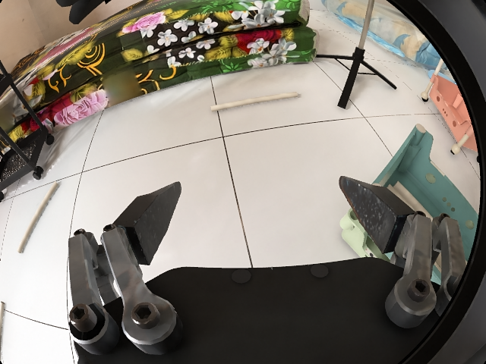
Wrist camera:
After a 8 inches push forward along its pointing axis, is the end effector still shy of the spot at (348, 219)? No.
How far left/right must the TCP travel to sit in line with the spot at (348, 219)? In inches, please. Right: 5.3 inches.
Tell me which way, left or right, the TCP should go for the spot at (418, 181). Right.
How far is the fingertip position from the spot at (461, 198)? In inches, please. 16.0 inches.
Measured only along the gripper's pointing direction, how far away from the fingertips is the spot at (418, 181)? In inches, please. 6.4 inches.
